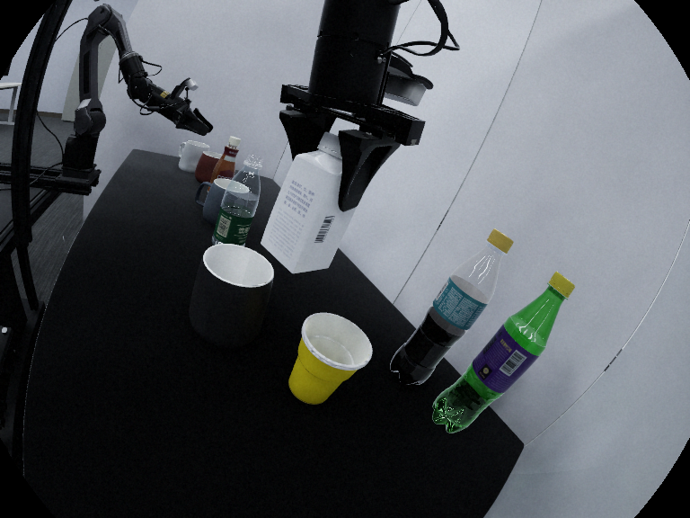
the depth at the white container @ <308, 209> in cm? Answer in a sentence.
The white container @ <308, 209> lies at roughly 21.8 cm from the camera.
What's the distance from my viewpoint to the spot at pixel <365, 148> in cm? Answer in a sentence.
The image puts the spot at pixel <365, 148> at a depth of 17.1 cm.
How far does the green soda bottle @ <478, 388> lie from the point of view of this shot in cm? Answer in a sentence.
The green soda bottle @ <478, 388> has a depth from the camera of 25.9 cm.
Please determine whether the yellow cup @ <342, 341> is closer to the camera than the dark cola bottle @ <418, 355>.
Yes
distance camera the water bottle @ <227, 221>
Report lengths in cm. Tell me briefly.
The depth of the water bottle @ <227, 221> is 40.0 cm.
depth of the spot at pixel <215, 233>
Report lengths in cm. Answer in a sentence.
Relative to the camera, the spot at pixel <215, 233> sits at a depth of 41.7 cm.
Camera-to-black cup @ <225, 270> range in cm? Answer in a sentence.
From where the picture was taken, the black cup @ <225, 270> is about 31.7 cm away.
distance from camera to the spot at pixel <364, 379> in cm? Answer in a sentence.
The spot at pixel <364, 379> is at a depth of 32.9 cm.
